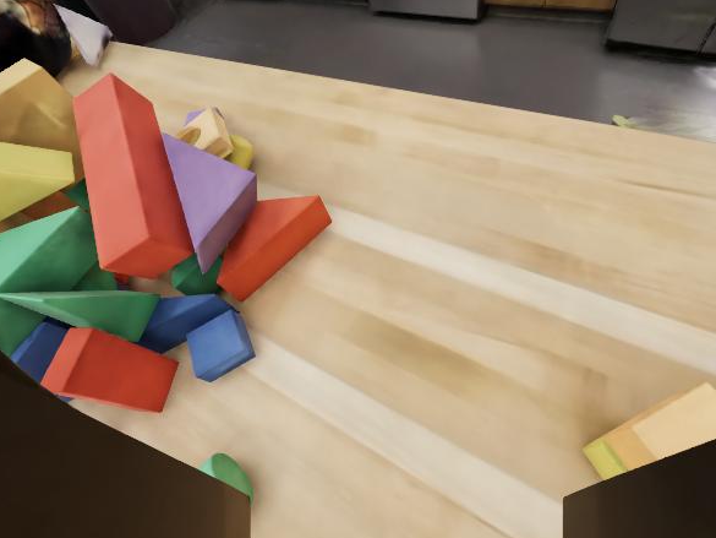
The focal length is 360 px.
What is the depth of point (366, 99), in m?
0.415
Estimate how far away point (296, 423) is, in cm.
24.1
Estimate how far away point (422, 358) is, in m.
0.249
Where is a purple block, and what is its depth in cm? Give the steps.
Position in the image: (203, 202)
Edge pixels: (181, 203), (256, 182)
Size in pixels = √((256 - 181)² + (203 - 182)²) = 78 px
Real size ≈ 5.6 cm
Distance = focal length · real size / size in pixels = 360 · 5.6 / 78 = 25.8 cm
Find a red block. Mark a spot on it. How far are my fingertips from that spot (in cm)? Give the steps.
Where the fingertips would meet: at (406, 517), depth ≈ 8.6 cm
Red block: at (129, 370), depth ≈ 23.8 cm
Forward = object depth - fingertip depth = 23.8 - 8.6 = 15.2 cm
Right of the fingertips ≈ -17.5 cm
Down from the fingertips ≈ 1.5 cm
Straight-line distance = √(forward² + right² + down²) = √(15.2² + (-17.5)² + 1.5²) = 23.2 cm
